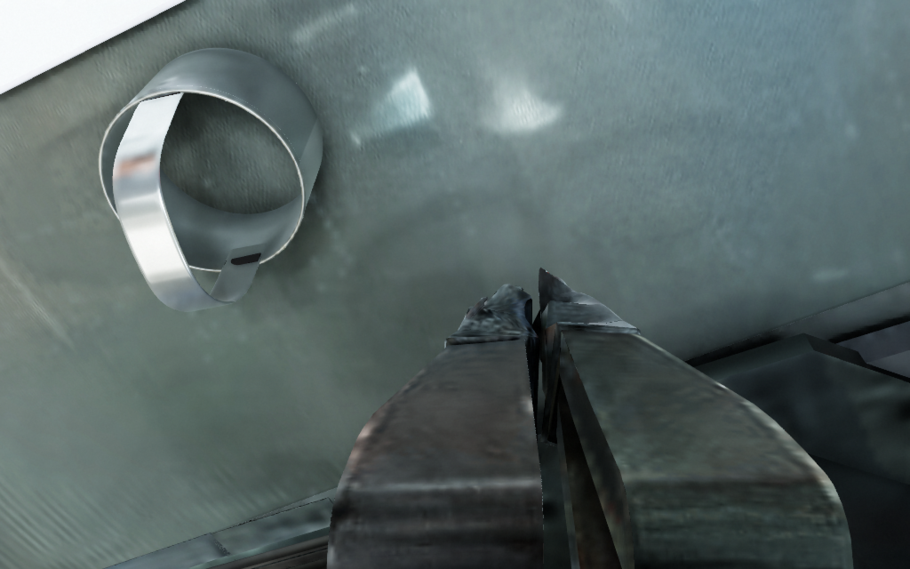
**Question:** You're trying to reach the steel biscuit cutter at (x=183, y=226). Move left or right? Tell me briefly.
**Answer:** Going by the photo, left.

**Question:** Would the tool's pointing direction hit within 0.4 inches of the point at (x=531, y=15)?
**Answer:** no

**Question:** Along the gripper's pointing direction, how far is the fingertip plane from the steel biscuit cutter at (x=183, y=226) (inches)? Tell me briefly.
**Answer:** 3.5 inches ahead.

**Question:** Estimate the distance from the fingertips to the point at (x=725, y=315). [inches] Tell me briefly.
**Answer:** Around 6.1 inches to the point at (x=725, y=315).

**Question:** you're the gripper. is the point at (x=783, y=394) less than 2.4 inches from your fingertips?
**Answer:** no

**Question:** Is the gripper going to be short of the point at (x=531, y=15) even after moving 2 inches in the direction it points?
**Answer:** yes

